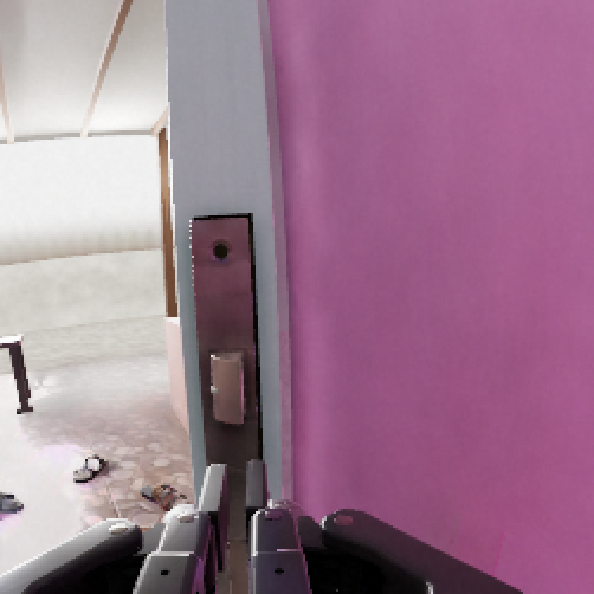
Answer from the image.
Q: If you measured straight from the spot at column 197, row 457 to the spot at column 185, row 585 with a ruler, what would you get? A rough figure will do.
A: About 4 inches
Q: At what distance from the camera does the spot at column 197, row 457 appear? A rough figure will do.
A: About 7 inches
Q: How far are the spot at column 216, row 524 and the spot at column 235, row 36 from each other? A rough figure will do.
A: About 7 inches
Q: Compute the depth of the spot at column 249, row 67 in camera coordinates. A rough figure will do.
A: About 7 inches
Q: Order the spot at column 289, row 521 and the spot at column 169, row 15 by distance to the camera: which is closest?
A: The spot at column 289, row 521
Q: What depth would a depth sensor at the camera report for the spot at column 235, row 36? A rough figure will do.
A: About 7 inches
